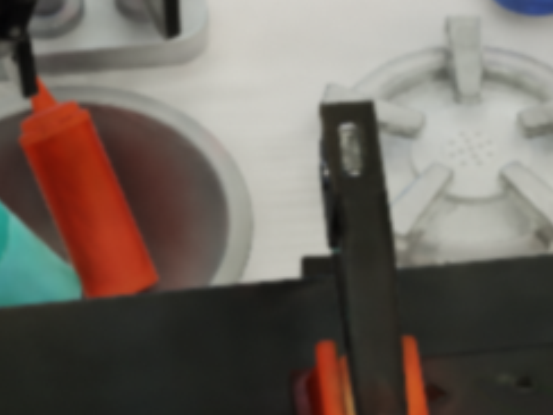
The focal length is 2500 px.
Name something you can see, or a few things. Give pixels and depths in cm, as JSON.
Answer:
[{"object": "red squeeze bottle", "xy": [75, 191], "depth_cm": 114.9}]

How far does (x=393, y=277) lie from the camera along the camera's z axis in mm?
682

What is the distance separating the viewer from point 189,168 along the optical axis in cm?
117.4

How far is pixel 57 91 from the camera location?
1.18 m

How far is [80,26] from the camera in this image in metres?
1.19

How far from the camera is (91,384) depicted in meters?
0.71

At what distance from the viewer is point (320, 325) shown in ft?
2.37

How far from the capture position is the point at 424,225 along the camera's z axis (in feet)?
3.67

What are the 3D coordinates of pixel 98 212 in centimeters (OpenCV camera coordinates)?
(-8.2, 0.2, 115.1)

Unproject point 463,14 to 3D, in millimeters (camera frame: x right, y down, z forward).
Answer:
(90, -93, 1220)

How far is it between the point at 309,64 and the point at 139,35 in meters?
0.08

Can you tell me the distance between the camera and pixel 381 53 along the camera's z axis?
47.39 inches
